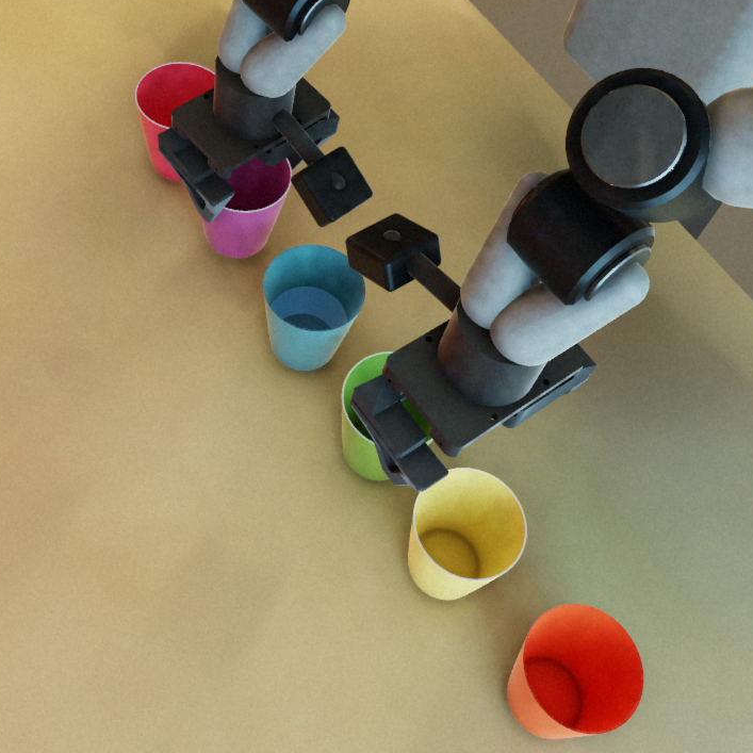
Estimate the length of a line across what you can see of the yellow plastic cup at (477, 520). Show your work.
Real size ~ 8.9 cm
Edges: (408, 561), (516, 498)
Apparent size = sqrt((516 - 408)**2 + (561 - 498)**2) = 125 px
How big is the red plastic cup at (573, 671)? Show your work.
Real size ~ 8.4 cm
Edges: (511, 671), (643, 671)
Apparent size = 643 - 511 = 132 px
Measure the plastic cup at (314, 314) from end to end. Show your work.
Real size ~ 10.1 cm
Edges: (314, 245), (314, 369)
Apparent size = 369 - 245 = 124 px
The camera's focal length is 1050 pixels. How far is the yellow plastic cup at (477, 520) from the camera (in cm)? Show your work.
Depth = focal length * real size / apparent size = 1050 * 8.9 / 125 = 74.8 cm
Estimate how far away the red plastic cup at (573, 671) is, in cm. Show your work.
Depth = focal length * real size / apparent size = 1050 * 8.4 / 132 = 66.8 cm
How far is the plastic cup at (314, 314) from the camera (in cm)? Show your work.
Depth = focal length * real size / apparent size = 1050 * 10.1 / 124 = 85.5 cm
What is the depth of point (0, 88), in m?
0.967
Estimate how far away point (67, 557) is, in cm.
73.2
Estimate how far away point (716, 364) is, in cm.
90.6
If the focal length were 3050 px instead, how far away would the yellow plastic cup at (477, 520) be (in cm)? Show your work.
Depth = focal length * real size / apparent size = 3050 * 8.9 / 125 = 217.2 cm
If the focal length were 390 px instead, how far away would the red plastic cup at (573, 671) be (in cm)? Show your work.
Depth = focal length * real size / apparent size = 390 * 8.4 / 132 = 24.8 cm
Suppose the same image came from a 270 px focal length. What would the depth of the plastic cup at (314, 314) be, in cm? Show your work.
Depth = focal length * real size / apparent size = 270 * 10.1 / 124 = 22.0 cm
